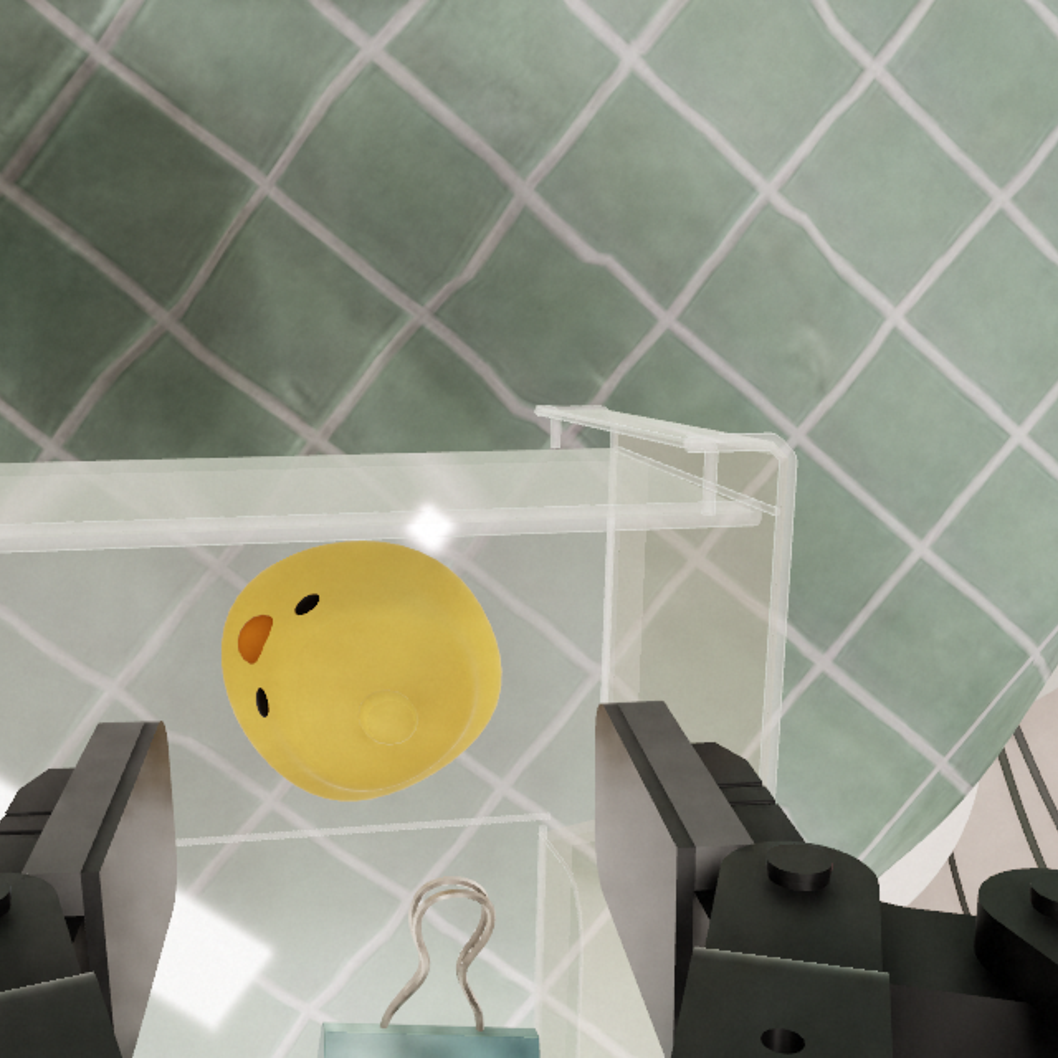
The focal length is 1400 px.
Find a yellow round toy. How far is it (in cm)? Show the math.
Location: (308, 673)
Edges: (241, 725), (480, 605)
Apparent size = √((480 − 241)² + (725 − 605)²) = 267 px
True size ≈ 3.7 cm
Depth = focal length × true size ÷ apparent size = 1400 × 3.7 ÷ 267 = 19.4 cm
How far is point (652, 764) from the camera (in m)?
0.13
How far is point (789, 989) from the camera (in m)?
0.09
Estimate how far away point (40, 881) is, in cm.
11.3
